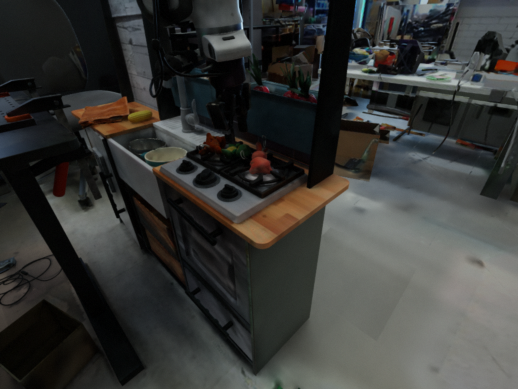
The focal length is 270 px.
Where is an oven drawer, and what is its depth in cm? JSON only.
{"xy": [224, 321], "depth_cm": 81.7}
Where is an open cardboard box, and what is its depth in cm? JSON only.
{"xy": [28, 354], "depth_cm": 86.0}
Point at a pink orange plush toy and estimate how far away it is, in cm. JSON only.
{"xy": [263, 166], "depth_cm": 59.0}
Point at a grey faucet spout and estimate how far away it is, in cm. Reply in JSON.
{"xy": [181, 92], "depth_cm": 83.4}
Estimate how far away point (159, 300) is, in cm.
102.8
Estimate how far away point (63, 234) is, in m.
0.759
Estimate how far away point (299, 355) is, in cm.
85.1
